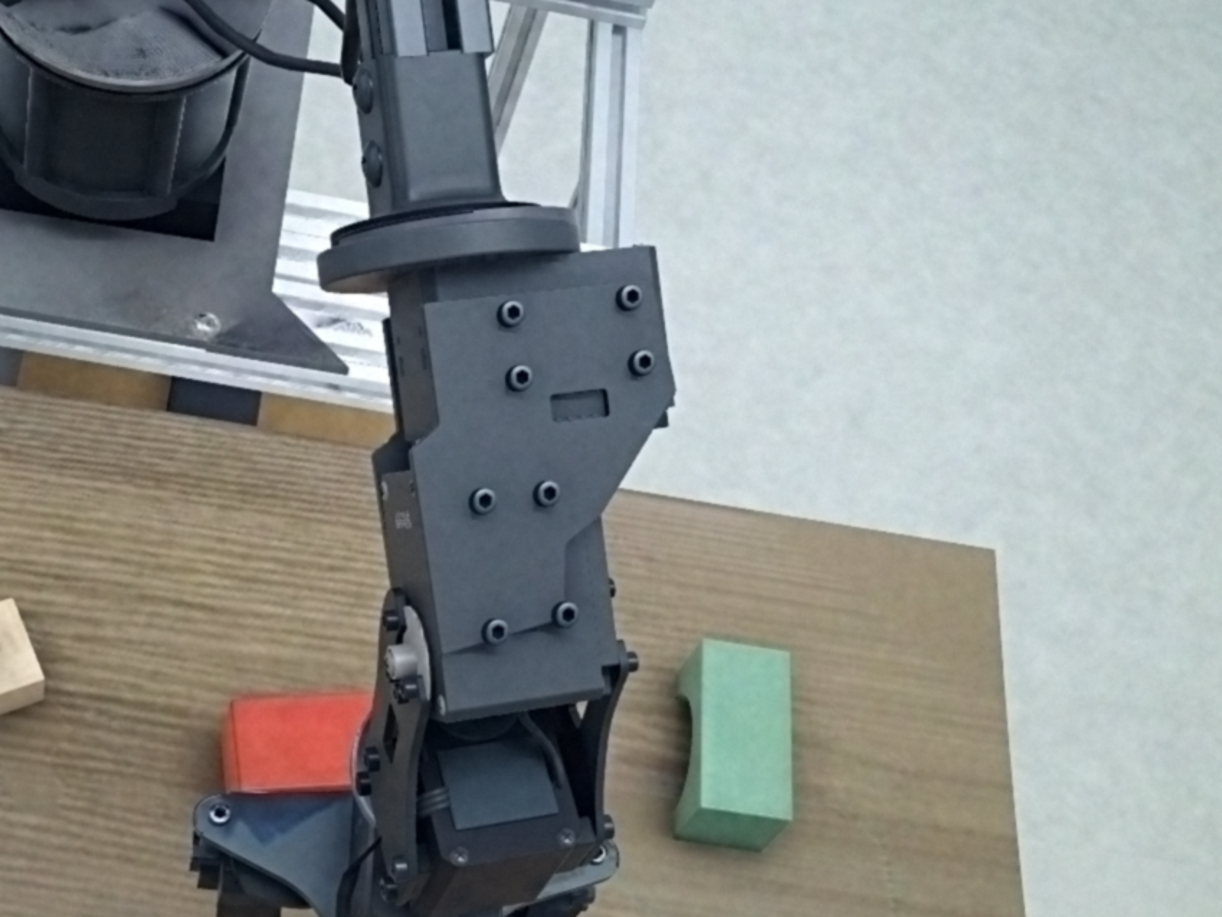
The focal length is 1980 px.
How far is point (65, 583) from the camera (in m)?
0.65
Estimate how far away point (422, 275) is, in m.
0.36
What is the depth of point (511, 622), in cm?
35.8
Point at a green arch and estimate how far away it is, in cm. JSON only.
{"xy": [752, 696], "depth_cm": 63.4}
